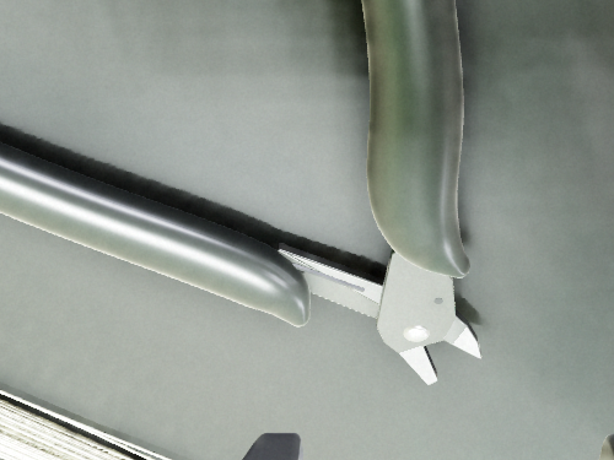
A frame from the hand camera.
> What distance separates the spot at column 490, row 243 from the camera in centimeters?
16.9 centimetres
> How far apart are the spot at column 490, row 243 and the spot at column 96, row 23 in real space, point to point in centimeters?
7.4 centimetres
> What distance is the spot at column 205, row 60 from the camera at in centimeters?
14.3 centimetres
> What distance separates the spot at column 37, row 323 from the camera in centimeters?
18.8 centimetres
